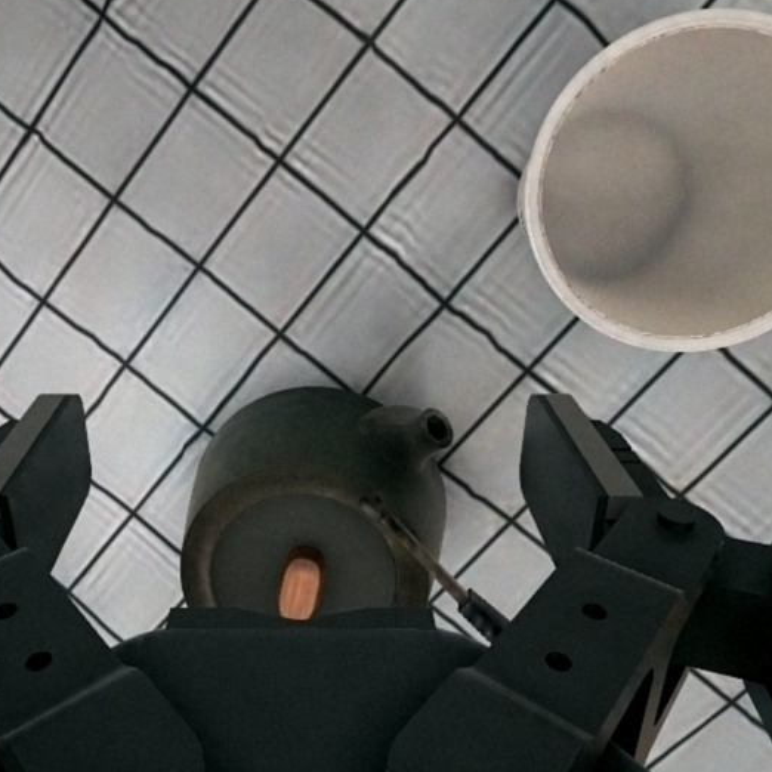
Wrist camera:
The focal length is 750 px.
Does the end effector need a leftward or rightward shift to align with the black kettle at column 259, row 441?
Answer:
left
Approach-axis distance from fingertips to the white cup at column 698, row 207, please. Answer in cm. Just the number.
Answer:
9.9
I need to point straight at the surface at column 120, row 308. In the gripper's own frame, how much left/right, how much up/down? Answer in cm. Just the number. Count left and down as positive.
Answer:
(7.0, 2.1)
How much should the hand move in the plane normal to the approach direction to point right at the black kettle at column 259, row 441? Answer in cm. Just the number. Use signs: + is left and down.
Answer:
(1.6, 5.0)
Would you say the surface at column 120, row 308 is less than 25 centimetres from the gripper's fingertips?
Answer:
yes
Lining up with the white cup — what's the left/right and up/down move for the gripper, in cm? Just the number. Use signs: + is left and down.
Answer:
(-12.2, -2.3)
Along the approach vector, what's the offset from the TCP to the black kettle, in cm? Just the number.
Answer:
8.0
